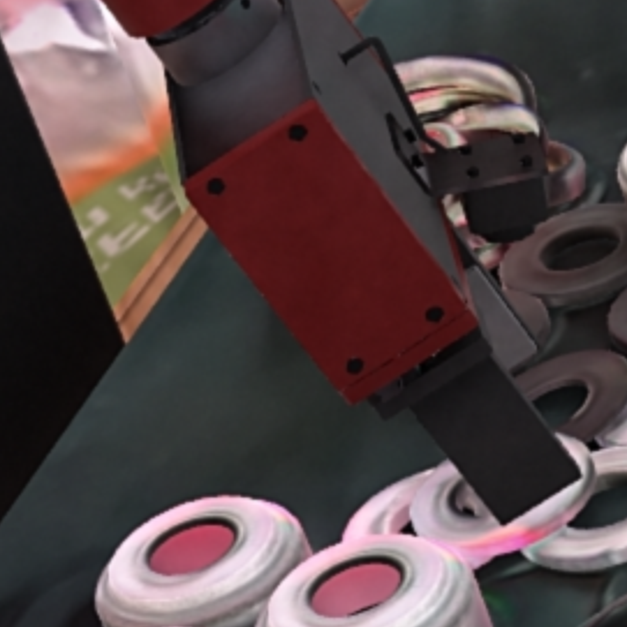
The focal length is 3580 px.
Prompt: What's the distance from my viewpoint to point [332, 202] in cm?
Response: 97.4 cm.

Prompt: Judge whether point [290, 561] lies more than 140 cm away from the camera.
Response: No.

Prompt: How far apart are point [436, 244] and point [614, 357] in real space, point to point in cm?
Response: 16.4 cm.

